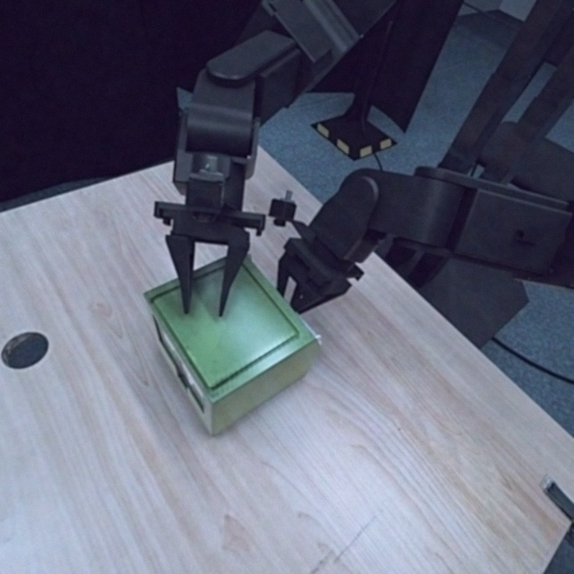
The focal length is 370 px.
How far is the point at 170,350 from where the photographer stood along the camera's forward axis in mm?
419

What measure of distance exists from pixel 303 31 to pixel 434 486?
0.581 meters

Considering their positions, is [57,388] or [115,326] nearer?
[57,388]

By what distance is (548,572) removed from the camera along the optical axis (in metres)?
0.938

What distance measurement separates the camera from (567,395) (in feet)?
4.115

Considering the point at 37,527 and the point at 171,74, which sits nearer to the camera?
the point at 37,527

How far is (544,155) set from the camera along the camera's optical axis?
1.283 metres

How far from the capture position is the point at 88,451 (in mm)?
398

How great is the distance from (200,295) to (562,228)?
361 mm

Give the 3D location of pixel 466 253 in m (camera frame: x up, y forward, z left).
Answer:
(0.032, 0.351, -0.172)

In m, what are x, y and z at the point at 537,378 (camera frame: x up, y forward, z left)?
(-0.317, 1.276, -0.869)

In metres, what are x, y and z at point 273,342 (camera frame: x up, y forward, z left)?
(-0.056, 0.367, 0.013)

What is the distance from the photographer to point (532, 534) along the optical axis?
16.46 inches

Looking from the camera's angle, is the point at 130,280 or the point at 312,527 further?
the point at 130,280

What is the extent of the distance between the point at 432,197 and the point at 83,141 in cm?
144.7

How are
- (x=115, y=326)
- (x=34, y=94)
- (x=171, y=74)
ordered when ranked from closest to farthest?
(x=115, y=326) < (x=34, y=94) < (x=171, y=74)

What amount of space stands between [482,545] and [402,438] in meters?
0.131

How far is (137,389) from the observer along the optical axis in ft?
1.455

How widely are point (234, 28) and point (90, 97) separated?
32.60 inches

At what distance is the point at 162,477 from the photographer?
394mm

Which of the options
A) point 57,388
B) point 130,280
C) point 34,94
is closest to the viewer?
point 57,388

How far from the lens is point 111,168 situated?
59.19 inches

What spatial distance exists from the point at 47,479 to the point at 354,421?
13.50 inches
